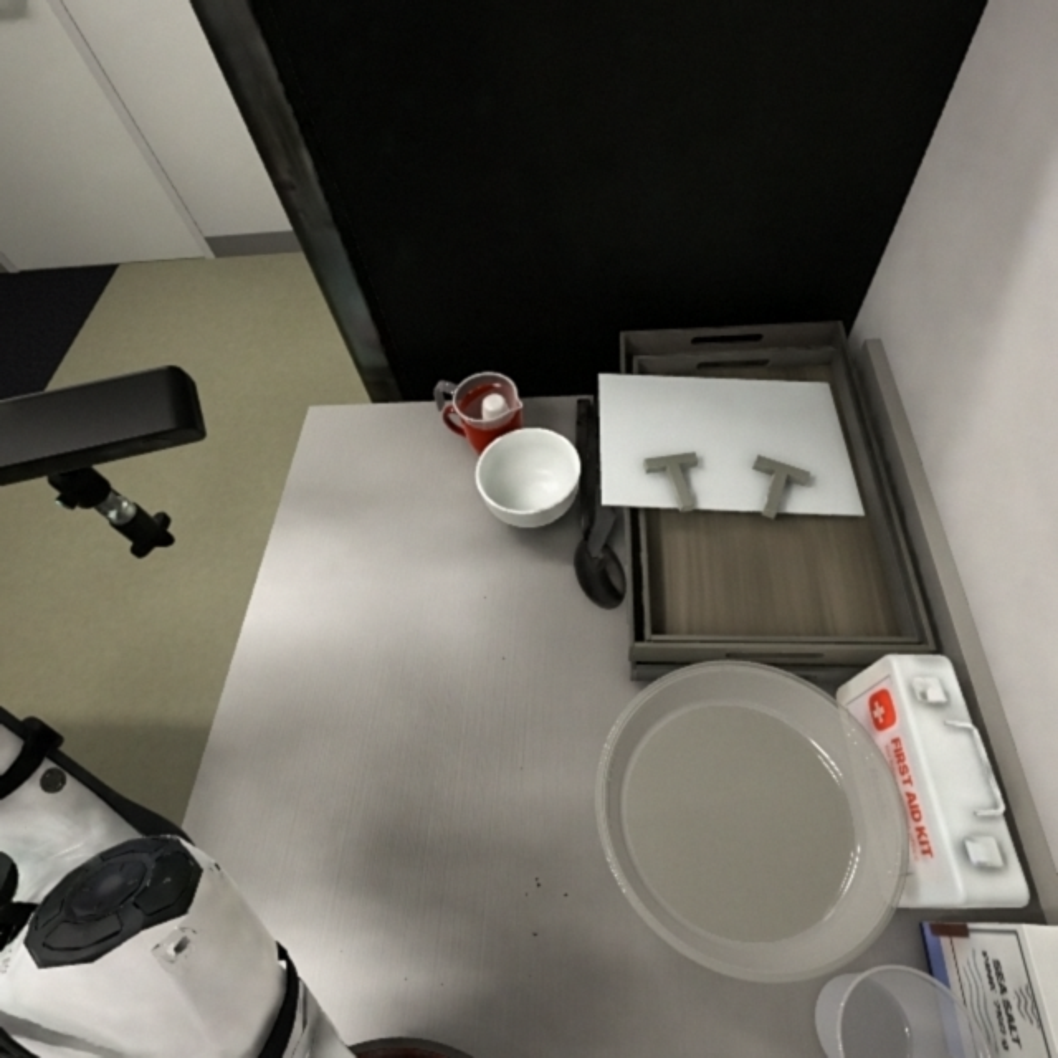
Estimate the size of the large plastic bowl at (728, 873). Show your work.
Physical size ≈ 26.1 cm
Edges: (648, 925), (856, 718)
Size in the image = √((856 - 648)² + (925 - 718)²) = 293 px
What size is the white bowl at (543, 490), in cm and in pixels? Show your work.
Physical size ≈ 13.0 cm
Edges: (476, 477), (578, 477)
Size in the image = 578 - 476 = 102 px
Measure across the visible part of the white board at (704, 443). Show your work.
Physical size ≈ 29.8 cm
Edges: (600, 439), (846, 449)
Size in the image = √((846 - 600)² + (449 - 439)²) = 246 px
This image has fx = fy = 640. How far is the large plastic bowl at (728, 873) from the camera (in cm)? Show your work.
Distance from the camera = focal length × physical size / size in the image = 640 × 26.1 / 293 = 57.0 cm
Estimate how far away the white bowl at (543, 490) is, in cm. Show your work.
Distance from the camera = focal length × physical size / size in the image = 640 × 13.0 / 102 = 81.6 cm
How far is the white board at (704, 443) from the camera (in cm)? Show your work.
Distance from the camera = focal length × physical size / size in the image = 640 × 29.8 / 246 = 77.5 cm
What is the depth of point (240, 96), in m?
0.67
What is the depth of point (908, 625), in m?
0.64
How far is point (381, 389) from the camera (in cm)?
104.2
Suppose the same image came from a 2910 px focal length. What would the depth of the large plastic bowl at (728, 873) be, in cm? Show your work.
Distance from the camera = focal length × physical size / size in the image = 2910 × 26.1 / 293 = 259.2 cm
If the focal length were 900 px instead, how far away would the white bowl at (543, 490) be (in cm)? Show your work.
Distance from the camera = focal length × physical size / size in the image = 900 × 13.0 / 102 = 114.7 cm
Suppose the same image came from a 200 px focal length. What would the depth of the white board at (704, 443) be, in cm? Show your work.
Distance from the camera = focal length × physical size / size in the image = 200 × 29.8 / 246 = 24.2 cm
